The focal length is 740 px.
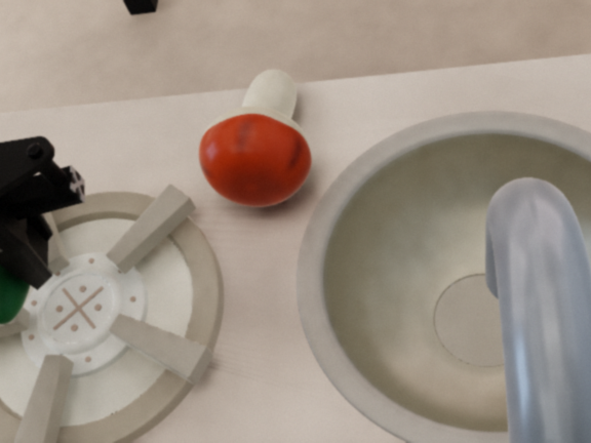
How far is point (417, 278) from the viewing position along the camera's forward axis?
0.376 m

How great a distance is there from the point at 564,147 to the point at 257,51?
959 millimetres

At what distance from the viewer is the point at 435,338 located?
363 mm

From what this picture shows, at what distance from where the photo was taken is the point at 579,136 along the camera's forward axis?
333 mm

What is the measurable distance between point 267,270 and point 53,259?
9.9 cm

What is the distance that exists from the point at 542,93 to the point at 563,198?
0.669 ft

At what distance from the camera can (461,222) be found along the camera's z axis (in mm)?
379

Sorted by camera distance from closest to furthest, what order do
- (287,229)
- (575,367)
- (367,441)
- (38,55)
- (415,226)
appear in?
(575,367) → (367,441) → (287,229) → (415,226) → (38,55)

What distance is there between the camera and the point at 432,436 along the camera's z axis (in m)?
0.282

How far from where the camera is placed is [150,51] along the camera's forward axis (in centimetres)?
129.7

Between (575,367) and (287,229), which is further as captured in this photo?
(287,229)

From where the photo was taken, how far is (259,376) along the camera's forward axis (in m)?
0.310

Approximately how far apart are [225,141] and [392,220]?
4.03 inches

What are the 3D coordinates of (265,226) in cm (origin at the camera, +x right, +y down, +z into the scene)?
(-1.4, 0.2, 34.7)

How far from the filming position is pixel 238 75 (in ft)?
4.015

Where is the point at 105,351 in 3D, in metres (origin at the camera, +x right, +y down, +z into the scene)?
(-0.083, 0.057, 0.324)

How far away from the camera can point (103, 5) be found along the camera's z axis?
138.7cm

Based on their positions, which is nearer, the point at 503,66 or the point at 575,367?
the point at 575,367

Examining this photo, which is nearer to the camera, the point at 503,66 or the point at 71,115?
the point at 503,66

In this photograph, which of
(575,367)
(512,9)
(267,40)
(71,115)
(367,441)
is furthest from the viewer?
(267,40)

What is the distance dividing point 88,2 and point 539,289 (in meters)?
1.398

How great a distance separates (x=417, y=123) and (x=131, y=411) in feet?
0.608

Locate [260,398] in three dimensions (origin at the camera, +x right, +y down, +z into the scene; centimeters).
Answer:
(-1.5, 7.3, 30.6)
